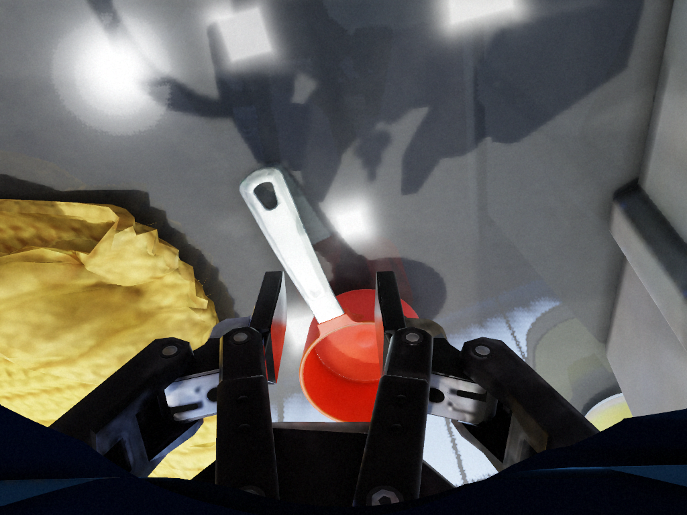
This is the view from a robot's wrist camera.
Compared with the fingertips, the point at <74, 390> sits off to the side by five inches to the left.
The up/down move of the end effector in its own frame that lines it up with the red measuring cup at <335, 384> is three inches down.
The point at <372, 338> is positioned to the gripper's right.
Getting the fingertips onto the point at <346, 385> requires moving zero inches to the right, four inches down and two inches forward.
